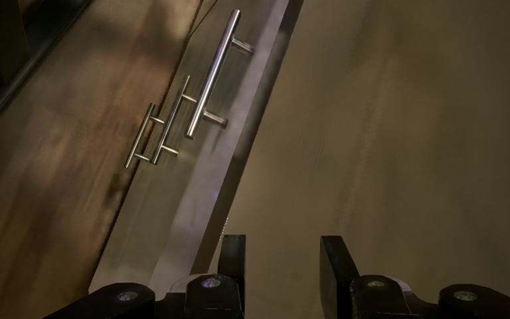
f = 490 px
> Aligning with point 157,279. Lateral correction? Vertical correction? [meters] Use signs: + is right and up.
-0.101, -0.132
> Along the gripper's forward direction, how far do the fingertips have left to point 157,279? [meters]
0.288
> Say how the jaws should travel, in their own frame, to arrive at point 374,132. [meters] Count right and up and forward as positive.
+0.079, +0.017, +0.210
> sideways + vertical offset from gripper axis to point 283,151
[meters] Use signs: + is right and up.
+0.010, +0.008
> How far past the fingertips, in the pointing direction, is point 283,151? [meters]
0.180
